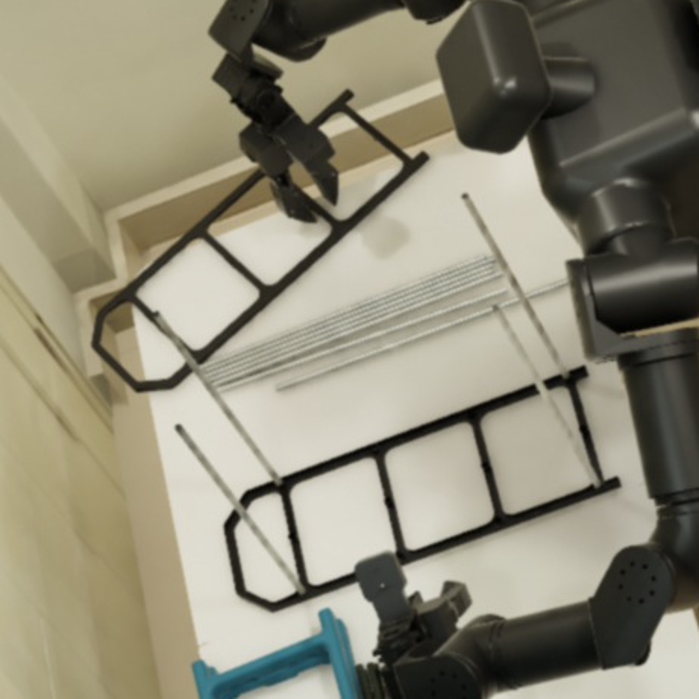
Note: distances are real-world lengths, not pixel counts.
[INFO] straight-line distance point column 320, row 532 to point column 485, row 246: 0.45 metres
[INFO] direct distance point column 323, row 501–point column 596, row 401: 0.37 metres
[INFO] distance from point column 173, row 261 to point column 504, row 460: 0.62 metres
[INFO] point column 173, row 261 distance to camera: 4.40 metres
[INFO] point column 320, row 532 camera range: 4.07 metres
